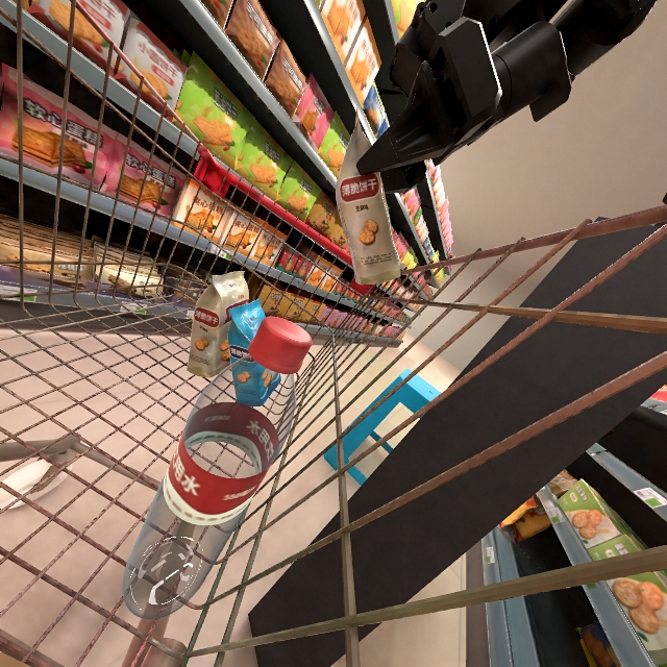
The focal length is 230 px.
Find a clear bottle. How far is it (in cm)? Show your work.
Location: (176, 535)
Edges: (166, 471), (245, 510)
Size in pixels = sqrt((245 - 166)**2 + (510 - 471)**2) = 88 px
True size ~ 5.6 cm
Distance from the camera = focal length * true size / size in pixels = 230 * 5.6 / 88 = 14.6 cm
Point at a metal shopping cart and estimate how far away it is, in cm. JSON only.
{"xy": [150, 641], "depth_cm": 16.8}
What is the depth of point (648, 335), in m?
0.235
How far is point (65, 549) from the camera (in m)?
0.175
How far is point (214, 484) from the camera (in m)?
0.129
